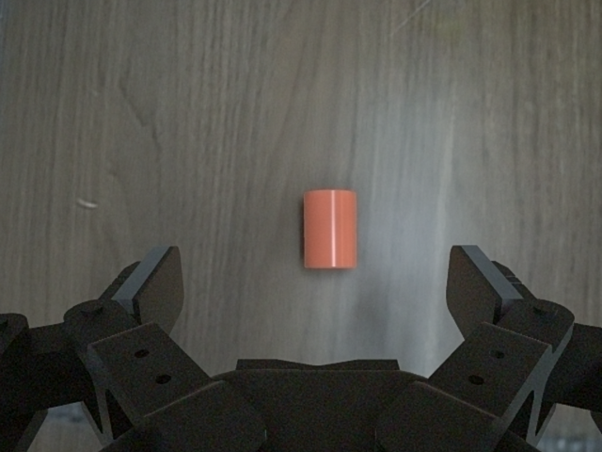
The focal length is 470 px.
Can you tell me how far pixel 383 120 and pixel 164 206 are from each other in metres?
0.121

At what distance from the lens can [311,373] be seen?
0.284 ft

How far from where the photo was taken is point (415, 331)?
235mm

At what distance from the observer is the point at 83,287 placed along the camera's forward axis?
0.242 meters

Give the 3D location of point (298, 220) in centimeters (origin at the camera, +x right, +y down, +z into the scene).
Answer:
(-0.1, -0.3, 24.1)

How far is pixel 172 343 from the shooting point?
8.6 cm

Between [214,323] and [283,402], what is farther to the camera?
[214,323]

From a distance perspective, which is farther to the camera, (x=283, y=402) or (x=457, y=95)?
(x=457, y=95)

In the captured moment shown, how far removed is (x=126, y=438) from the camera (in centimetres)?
7.3

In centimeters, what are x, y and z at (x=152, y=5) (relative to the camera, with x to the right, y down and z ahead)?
(-7.8, -11.7, 25.1)

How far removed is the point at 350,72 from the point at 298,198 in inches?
2.79

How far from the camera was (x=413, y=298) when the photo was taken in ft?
0.776

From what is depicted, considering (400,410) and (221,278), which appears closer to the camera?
(400,410)

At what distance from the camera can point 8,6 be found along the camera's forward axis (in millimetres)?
253

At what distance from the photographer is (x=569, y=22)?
244 millimetres

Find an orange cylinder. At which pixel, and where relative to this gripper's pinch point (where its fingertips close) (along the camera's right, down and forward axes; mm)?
(333, 205), offset (10, -22, 60)

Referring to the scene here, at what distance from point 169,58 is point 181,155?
0.052 meters

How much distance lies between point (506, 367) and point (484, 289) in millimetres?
43
